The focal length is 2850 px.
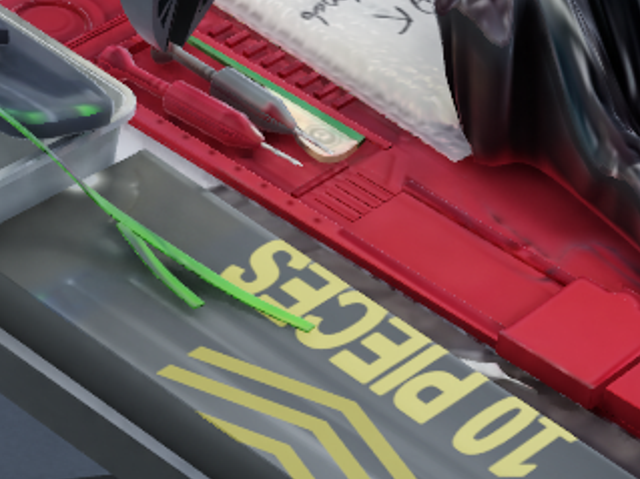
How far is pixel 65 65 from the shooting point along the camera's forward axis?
48.59 inches

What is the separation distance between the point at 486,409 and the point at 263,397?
0.292ft

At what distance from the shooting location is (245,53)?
1.369 meters

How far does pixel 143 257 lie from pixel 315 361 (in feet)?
0.288

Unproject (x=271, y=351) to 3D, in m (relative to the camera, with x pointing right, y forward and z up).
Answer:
(-0.020, 1.158, -0.046)

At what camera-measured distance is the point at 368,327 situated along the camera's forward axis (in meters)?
1.174

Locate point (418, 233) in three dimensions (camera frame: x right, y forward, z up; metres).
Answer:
(0.044, 1.269, 0.003)

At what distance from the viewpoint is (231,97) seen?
4.341 ft

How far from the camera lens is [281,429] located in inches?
44.17

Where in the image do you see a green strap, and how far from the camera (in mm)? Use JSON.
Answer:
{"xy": [131, 231], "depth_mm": 1190}

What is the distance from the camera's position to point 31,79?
1217 mm

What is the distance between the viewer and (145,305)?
1177mm

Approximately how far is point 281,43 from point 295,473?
1.081 ft

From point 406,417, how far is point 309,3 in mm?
323

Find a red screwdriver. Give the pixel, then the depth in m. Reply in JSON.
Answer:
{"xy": [215, 113], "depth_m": 1.307}

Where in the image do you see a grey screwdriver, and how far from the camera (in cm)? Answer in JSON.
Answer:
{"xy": [269, 111], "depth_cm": 131.2}

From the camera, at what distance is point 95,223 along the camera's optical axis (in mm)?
1218
